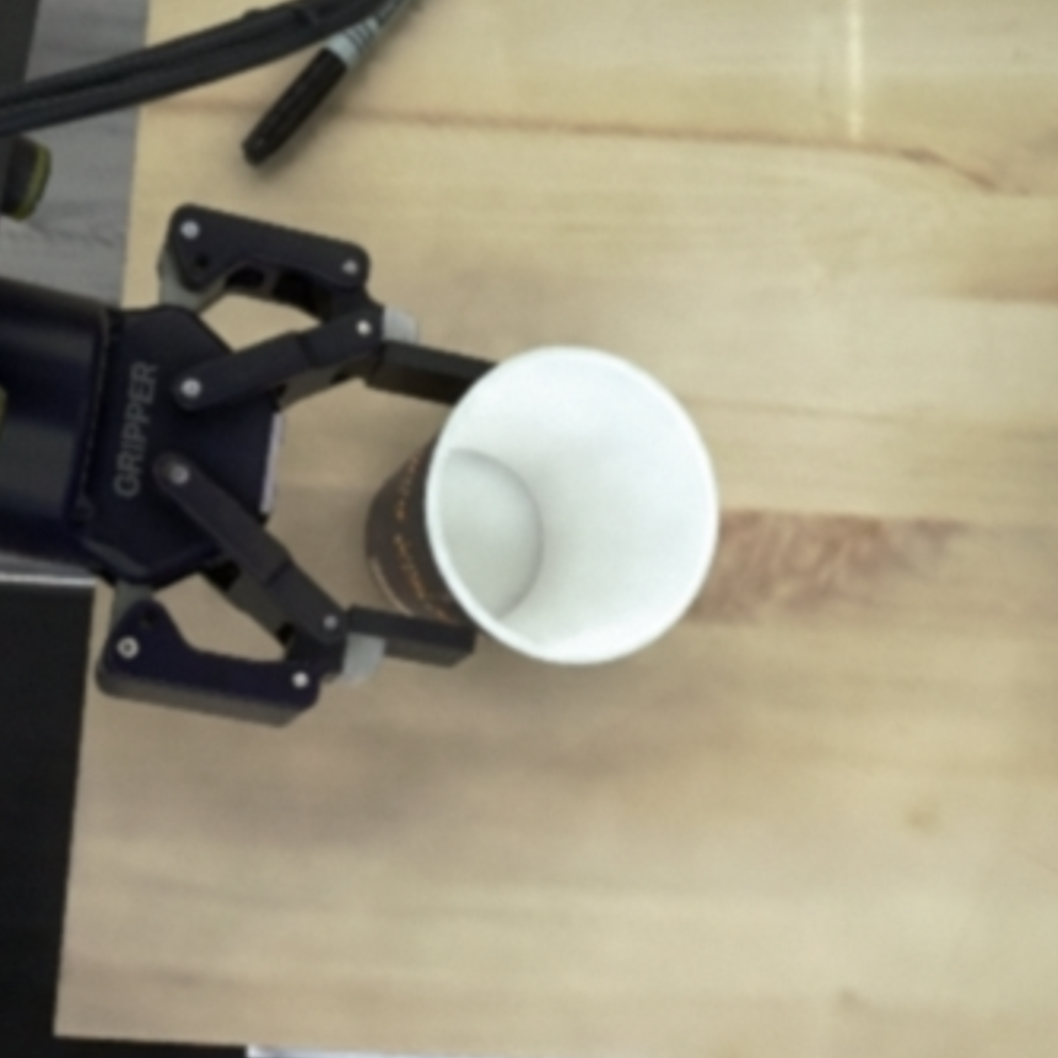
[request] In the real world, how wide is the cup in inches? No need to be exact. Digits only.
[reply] 4
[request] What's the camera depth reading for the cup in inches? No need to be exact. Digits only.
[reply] 21
